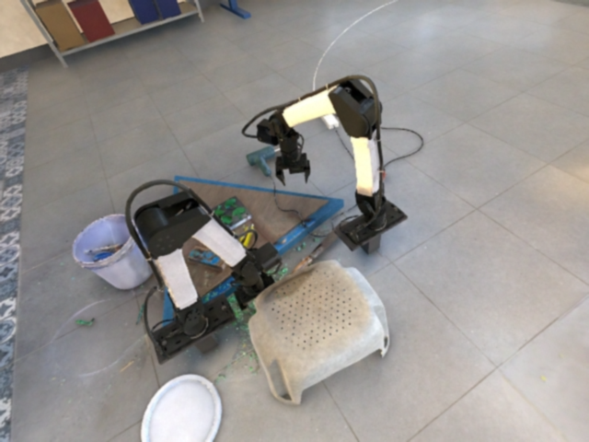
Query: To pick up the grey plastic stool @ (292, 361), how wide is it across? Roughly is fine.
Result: Close to 0.3 m.
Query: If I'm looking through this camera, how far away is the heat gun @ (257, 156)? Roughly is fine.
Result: 1.5 m, roughly.
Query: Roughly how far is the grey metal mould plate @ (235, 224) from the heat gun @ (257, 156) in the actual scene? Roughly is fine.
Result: Around 0.4 m.
